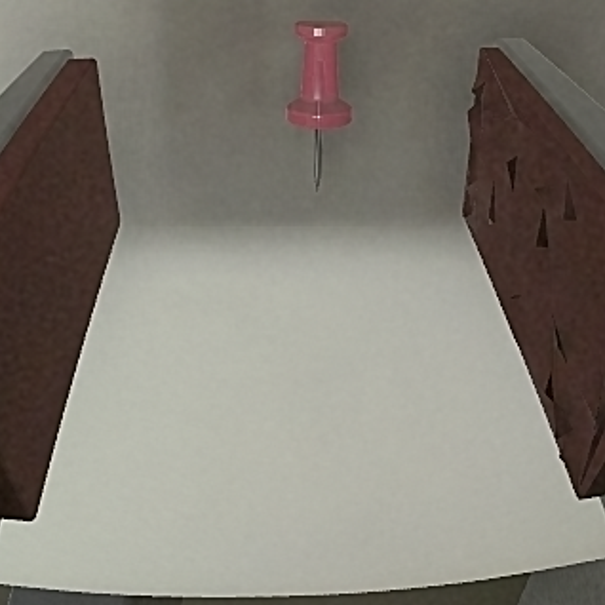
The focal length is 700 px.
For the surface at (579, 573) versus the pink push pin at (324, 96), the deeper object is the surface at (579, 573).
Seen from the camera, the surface at (78, 71) lies at a depth of 6.4 cm.
The distance between the lens and the surface at (307, 493) is 13.6 cm.
Of the two, the surface at (345, 210) and the surface at (478, 147), the farther is the surface at (345, 210).
The distance from the camera to the surface at (198, 379) comes out to 11.8 cm.
From where the picture was taken, the surface at (86, 48) is about 8.6 cm away.
